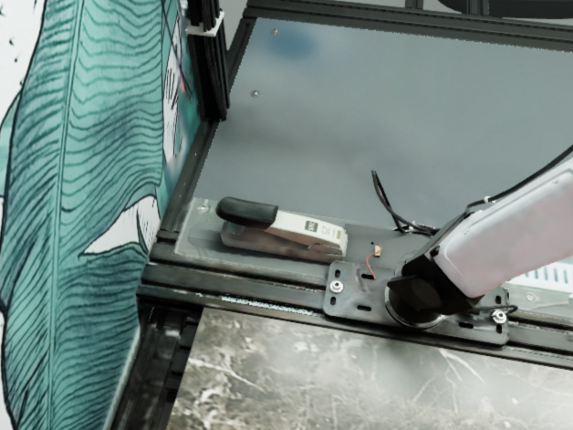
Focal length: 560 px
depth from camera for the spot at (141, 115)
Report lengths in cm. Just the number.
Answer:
57.9
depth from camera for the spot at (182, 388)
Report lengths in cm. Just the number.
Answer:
57.7
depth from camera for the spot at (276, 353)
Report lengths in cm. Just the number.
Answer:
59.7
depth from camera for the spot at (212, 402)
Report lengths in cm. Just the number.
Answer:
56.8
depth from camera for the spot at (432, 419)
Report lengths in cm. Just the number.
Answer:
55.6
